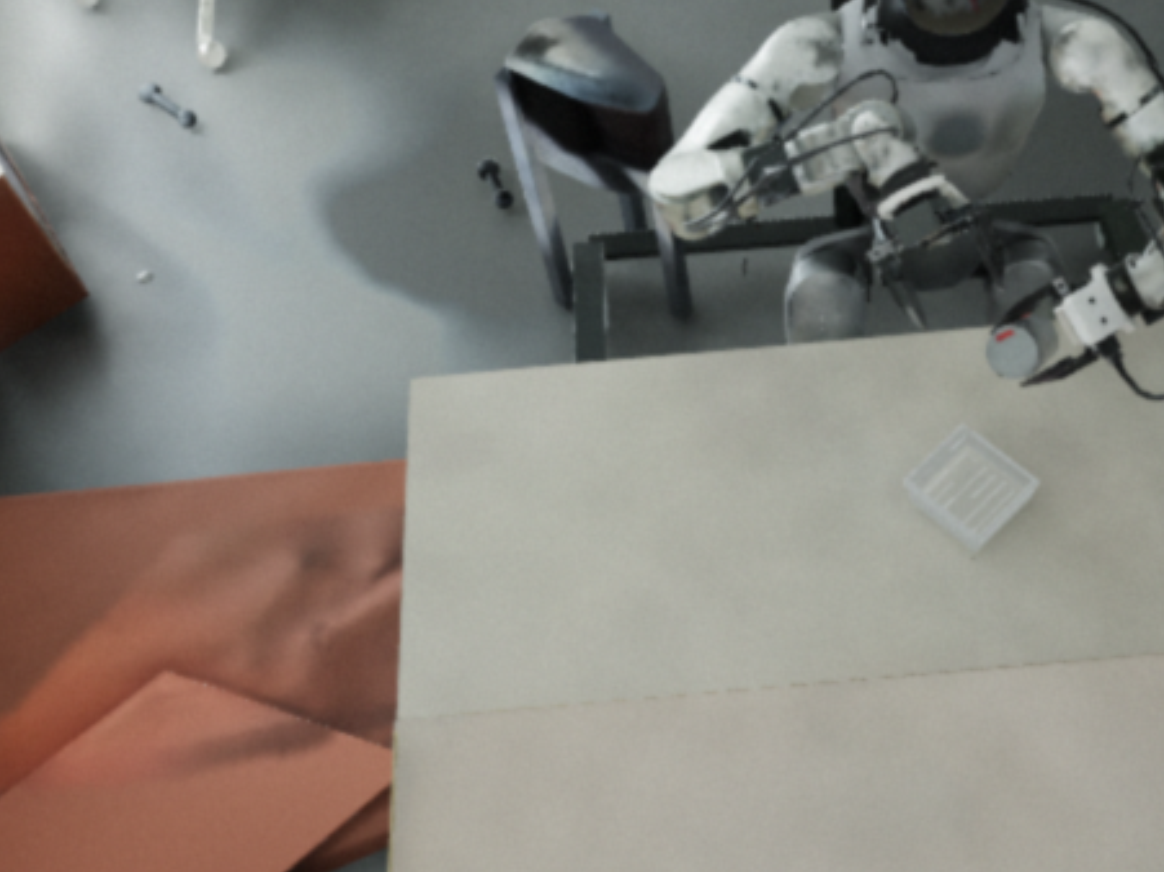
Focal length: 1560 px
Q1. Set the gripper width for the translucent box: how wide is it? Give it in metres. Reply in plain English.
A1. Somewhere near 0.10 m.

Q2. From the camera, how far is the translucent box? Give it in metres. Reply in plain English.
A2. Looks like 1.59 m.

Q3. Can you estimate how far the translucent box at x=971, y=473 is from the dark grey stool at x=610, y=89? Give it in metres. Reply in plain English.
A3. 0.88 m

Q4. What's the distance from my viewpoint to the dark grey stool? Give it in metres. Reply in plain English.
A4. I'd estimate 2.17 m.

